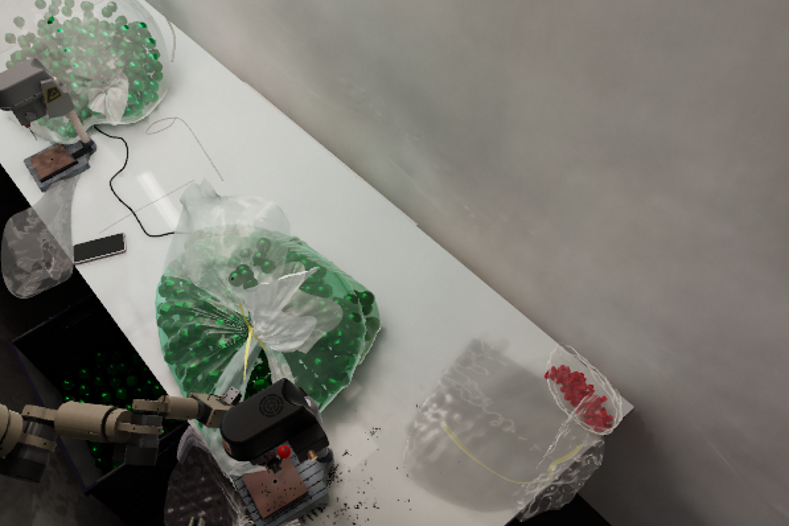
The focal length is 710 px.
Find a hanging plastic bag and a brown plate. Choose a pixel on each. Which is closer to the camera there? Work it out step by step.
Hanging plastic bag: at (23, 243), depth ≈ 205.8 cm
Brown plate: at (287, 490), depth ≈ 154.5 cm
Compare the depths: 154.5 < 205.8
Closer to the camera: brown plate
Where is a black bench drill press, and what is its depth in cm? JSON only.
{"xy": [275, 424], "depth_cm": 129.7}
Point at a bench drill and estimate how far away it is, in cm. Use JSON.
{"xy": [48, 98], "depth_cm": 206.0}
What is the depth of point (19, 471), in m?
1.349
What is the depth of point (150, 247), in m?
2.039
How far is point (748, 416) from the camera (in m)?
1.304
